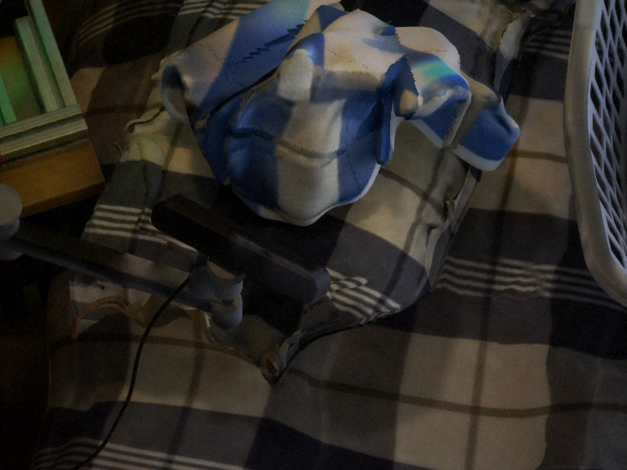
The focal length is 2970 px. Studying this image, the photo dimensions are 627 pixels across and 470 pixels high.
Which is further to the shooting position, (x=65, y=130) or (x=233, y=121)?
(x=65, y=130)

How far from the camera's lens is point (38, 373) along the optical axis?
417.9cm

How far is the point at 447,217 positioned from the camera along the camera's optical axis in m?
3.406

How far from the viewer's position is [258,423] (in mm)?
3431

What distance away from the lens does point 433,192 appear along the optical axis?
3.403m

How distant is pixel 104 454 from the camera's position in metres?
3.413

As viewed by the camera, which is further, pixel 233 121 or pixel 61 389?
pixel 61 389

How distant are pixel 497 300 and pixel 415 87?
370 mm

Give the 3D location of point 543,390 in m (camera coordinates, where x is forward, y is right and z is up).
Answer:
(3.463, 0.267, -0.181)

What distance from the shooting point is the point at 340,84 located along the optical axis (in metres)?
3.239

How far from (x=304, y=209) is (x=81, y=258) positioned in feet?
1.861

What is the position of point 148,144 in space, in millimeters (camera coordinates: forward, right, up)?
(3449, -191, 105)

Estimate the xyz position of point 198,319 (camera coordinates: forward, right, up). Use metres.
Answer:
(3.329, -0.128, -0.095)

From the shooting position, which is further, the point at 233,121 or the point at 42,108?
the point at 42,108

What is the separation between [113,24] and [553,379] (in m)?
0.730

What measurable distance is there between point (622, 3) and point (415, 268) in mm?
454

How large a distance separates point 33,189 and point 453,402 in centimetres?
55.1

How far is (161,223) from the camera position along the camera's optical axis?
2.692 metres

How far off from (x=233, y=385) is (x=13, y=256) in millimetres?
671

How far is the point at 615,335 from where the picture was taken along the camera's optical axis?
346.6cm

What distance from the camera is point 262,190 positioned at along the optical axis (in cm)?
332.0
